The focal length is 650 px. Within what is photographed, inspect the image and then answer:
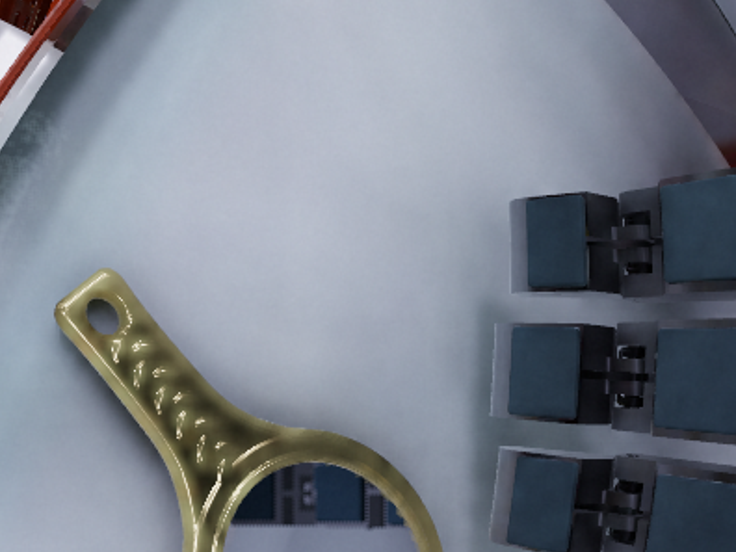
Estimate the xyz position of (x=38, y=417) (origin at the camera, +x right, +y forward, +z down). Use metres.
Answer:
(-0.065, 0.114, 0.027)

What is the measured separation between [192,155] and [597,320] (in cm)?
16.2

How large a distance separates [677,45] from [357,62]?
315 mm

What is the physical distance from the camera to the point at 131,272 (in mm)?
132

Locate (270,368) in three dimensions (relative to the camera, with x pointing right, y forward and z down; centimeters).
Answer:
(-2.3, 14.8, 2.2)

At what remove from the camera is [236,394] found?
0.465ft

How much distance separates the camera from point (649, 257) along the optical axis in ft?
0.497

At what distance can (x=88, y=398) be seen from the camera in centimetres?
12.1

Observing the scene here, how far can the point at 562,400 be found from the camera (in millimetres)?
151

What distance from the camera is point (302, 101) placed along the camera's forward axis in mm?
170

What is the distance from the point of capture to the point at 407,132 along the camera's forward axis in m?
0.192

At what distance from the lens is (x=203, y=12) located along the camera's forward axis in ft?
0.517

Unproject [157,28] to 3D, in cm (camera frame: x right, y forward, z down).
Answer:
(-5.0, 14.8, -6.3)

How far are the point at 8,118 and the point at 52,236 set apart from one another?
384mm

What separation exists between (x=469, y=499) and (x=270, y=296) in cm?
8.4

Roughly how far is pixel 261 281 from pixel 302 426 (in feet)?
0.117

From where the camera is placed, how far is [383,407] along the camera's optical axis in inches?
6.56
